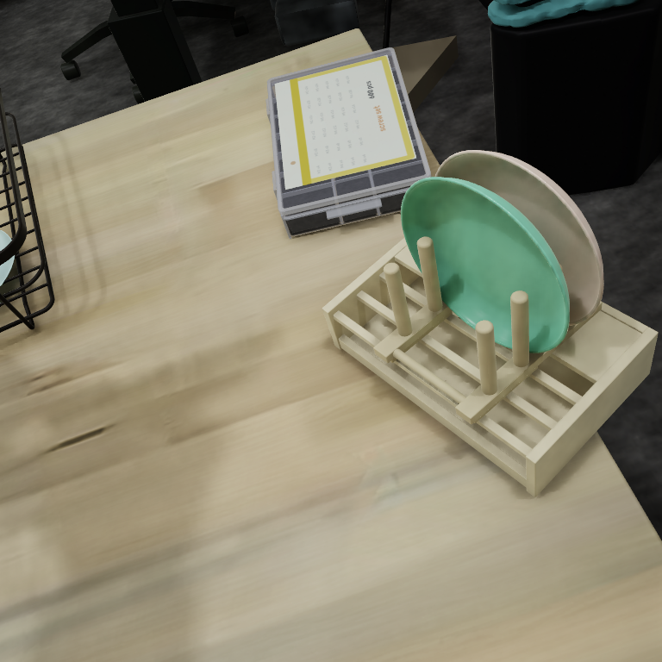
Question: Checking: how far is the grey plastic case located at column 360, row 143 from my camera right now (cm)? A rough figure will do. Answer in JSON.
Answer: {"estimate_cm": 64}

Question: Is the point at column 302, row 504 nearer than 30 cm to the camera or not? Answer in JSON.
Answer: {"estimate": false}

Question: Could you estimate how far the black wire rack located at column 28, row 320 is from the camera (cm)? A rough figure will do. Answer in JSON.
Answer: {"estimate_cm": 64}

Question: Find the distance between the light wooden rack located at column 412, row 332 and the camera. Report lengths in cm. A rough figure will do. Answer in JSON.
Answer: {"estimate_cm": 48}

